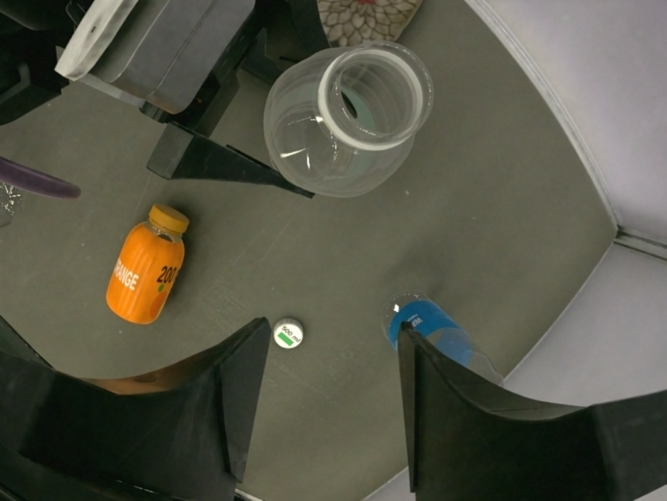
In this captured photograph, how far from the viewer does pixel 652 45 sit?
19.0 centimetres

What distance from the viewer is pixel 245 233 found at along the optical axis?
13.75 inches

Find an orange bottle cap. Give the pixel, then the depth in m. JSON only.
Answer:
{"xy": [167, 212], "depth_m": 0.294}

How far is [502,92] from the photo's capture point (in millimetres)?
351

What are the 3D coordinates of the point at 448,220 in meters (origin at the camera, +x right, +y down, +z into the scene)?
(0.131, -0.034, 0.379)

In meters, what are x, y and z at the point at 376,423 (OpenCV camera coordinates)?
(0.060, 0.238, 0.437)

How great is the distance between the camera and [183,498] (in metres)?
0.063

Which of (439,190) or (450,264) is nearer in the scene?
(439,190)

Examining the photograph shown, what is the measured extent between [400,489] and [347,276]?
428 mm

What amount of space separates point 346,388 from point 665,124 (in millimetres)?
508

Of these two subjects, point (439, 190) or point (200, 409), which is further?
point (439, 190)

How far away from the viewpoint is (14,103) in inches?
4.97

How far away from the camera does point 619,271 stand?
44.7cm

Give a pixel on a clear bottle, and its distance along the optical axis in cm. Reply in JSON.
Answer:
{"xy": [394, 93], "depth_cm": 14.5}

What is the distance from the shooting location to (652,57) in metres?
0.200

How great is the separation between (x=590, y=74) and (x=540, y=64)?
79mm

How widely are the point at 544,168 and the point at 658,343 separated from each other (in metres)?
0.302

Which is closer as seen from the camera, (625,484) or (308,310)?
(625,484)

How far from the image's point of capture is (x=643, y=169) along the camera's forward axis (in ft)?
1.073
